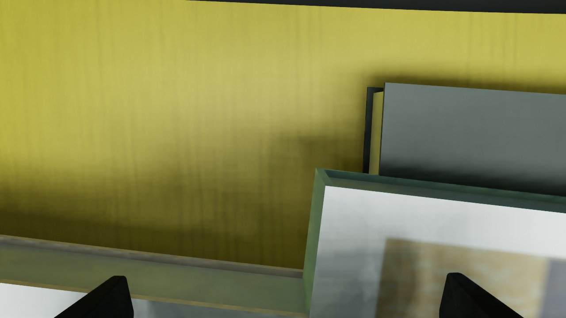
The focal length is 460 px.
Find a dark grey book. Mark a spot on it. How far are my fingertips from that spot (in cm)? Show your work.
Where the fingertips would meet: at (284, 293), depth ≈ 11.2 cm
Dark grey book: at (533, 132), depth ≈ 15.3 cm
Ahead = object depth - fingertip depth = 15.3 - 11.2 = 4.1 cm
Right of the fingertips ≈ 8.2 cm
Down from the fingertips ≈ -4.1 cm
Distance = √(ahead² + right² + down²) = √(4.1² + 8.2² + (-4.1)²) = 10.0 cm
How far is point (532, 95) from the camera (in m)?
0.152
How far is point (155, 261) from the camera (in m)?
0.162
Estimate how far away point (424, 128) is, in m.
0.153
